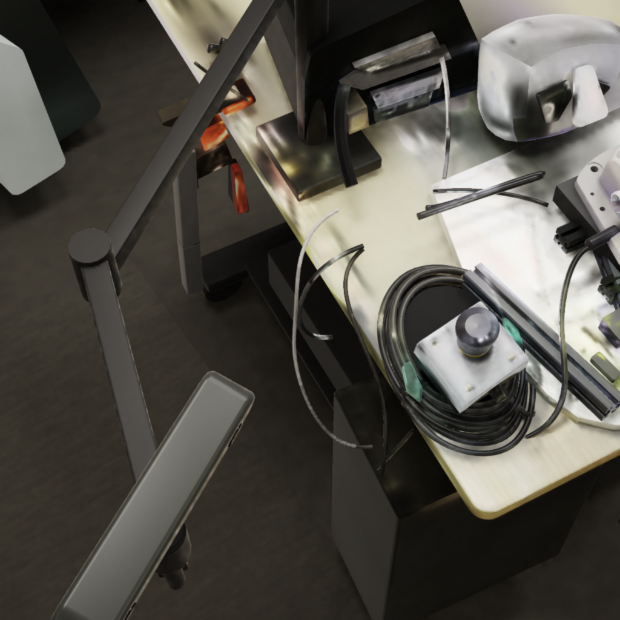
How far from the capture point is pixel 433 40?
120.9 centimetres

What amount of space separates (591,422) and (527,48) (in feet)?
1.350

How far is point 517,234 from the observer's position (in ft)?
4.030

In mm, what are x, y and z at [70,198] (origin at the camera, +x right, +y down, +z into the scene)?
(-491, -228, 2291)

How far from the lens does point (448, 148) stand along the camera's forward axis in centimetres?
126.2

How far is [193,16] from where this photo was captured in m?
1.435

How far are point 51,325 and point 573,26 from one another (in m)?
1.226

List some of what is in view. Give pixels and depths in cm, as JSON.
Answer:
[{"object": "emergency stop box", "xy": [475, 365], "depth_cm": 104.9}, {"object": "headset", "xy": [562, 79], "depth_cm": 123.0}]

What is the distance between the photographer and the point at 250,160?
1313mm

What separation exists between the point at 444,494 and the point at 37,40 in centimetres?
123.5

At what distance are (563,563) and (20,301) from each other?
1.112 metres

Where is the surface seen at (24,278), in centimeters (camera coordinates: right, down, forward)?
(-55.8, -6.1, 218.0)

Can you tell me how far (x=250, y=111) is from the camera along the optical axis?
134.5 centimetres

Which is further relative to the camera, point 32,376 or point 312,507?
point 32,376

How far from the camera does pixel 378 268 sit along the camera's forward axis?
1.218 m

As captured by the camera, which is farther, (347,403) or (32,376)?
(32,376)

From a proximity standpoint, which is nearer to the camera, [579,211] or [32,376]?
[579,211]

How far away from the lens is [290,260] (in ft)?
6.380
